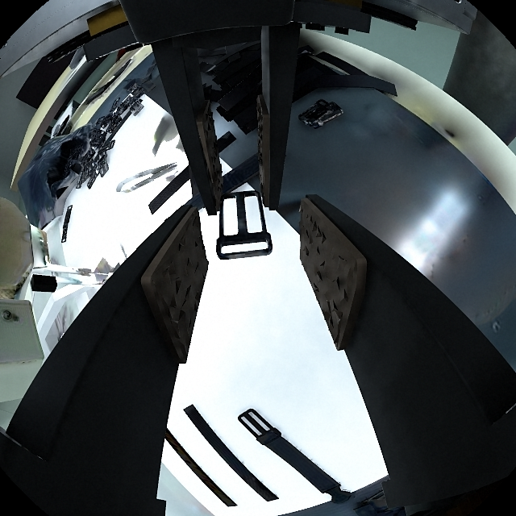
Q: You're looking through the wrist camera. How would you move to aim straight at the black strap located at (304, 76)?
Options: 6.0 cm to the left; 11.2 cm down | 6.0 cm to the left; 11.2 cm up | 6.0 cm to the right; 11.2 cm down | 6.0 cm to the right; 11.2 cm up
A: 6.0 cm to the right; 11.2 cm up
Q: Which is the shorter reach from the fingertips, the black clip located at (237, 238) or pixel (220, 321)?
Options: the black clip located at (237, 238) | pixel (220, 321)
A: the black clip located at (237, 238)
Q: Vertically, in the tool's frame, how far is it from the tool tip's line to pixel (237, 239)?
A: 0.5 cm down
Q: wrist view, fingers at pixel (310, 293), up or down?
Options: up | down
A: down
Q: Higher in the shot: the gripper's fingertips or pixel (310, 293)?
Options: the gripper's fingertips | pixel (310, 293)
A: the gripper's fingertips
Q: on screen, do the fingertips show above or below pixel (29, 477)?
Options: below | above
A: above
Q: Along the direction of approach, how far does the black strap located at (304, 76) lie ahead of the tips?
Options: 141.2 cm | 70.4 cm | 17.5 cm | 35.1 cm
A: 17.5 cm
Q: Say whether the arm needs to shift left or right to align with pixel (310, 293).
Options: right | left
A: right
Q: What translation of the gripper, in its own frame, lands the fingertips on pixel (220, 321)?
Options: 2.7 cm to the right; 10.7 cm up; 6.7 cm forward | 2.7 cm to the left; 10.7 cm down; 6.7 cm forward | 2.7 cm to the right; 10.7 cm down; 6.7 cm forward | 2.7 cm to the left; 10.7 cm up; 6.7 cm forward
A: 2.7 cm to the left; 10.7 cm down; 6.7 cm forward
